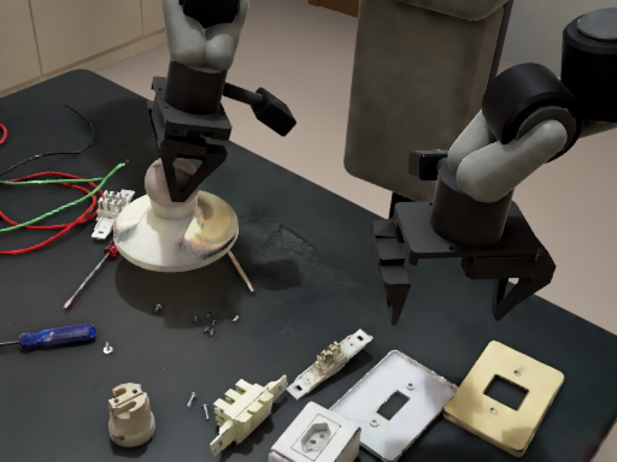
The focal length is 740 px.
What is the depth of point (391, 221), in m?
0.598
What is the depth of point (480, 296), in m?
0.856
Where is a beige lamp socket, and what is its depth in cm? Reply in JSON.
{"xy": [129, 408], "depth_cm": 65.1}
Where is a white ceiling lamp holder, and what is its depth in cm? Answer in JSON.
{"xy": [203, 244], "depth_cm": 78.9}
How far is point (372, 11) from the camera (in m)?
0.922
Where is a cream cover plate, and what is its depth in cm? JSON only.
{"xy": [482, 412], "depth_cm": 71.0}
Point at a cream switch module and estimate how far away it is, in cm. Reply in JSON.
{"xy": [240, 413], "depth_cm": 65.9}
